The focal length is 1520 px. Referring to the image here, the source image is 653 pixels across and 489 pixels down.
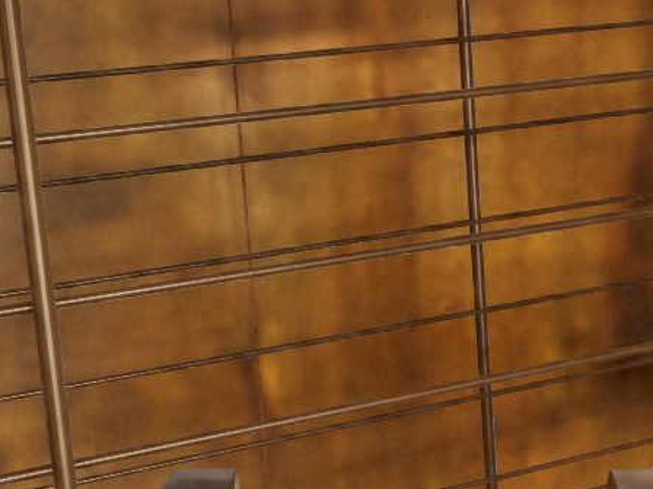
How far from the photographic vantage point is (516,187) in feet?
2.226

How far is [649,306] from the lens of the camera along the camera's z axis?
718 mm

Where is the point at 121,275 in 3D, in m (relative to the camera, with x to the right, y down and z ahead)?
(-0.061, 0.009, 0.458)

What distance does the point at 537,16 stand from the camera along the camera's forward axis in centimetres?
67.2

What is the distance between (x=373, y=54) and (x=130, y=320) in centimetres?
15.0

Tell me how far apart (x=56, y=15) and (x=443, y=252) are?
0.640 feet

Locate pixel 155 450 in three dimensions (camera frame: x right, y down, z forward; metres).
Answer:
(-0.032, 0.039, 0.287)

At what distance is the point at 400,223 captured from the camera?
2.153 feet

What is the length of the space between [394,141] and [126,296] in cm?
22.0

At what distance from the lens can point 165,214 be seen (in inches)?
24.10

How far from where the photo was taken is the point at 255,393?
638mm

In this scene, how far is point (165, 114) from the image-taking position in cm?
60.7

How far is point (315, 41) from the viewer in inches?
24.79

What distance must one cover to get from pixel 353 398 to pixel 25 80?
40.7cm

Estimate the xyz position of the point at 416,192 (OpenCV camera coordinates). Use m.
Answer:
(0.039, -0.022, 0.658)

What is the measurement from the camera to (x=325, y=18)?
0.630m
